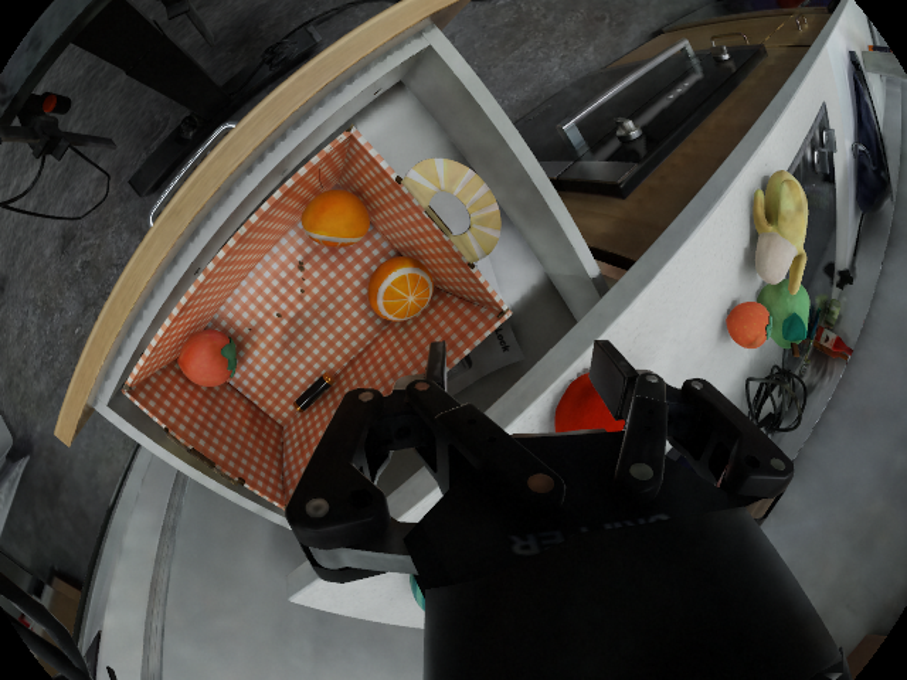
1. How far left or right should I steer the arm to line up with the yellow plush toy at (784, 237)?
Right 11.5 inches
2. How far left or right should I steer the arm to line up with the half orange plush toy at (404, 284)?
Left 2.8 inches
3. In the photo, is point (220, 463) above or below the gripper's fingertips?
Below
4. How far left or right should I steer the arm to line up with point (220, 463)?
Left 8.8 inches
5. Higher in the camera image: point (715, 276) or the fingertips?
Point (715, 276)
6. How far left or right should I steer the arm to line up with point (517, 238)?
Right 1.5 inches
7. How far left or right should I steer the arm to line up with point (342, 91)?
Left 4.0 inches
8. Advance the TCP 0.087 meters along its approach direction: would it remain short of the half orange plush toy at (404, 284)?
Yes
